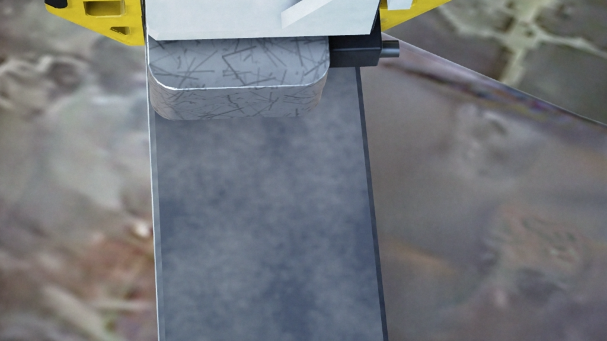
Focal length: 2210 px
Prompt: how far behind the spot at pixel <280, 68>, depth-wise, is the spot at pixel <123, 235>?
a: 96mm b: 166mm
Response: b

Prompt: Which of the spot at pixel <248, 18> and the spot at pixel <415, 128> is at the front, depth-wise?
a: the spot at pixel <415, 128> b: the spot at pixel <248, 18>
Response: b

Prompt: For my depth test, please say which of the spot at pixel <323, 333> and the spot at pixel <530, 72> is the farther object.
a: the spot at pixel <323, 333> b: the spot at pixel <530, 72>
Response: b

Prompt: Less than 1000mm from the camera: is that where the spot at pixel <367, 82> is?
a: Yes b: No
Response: a

Prompt: How much distance lies between the spot at pixel <248, 18> and the spot at pixel <367, 82>, point to point?
a: 327mm b: 509mm c: 210mm
Response: c

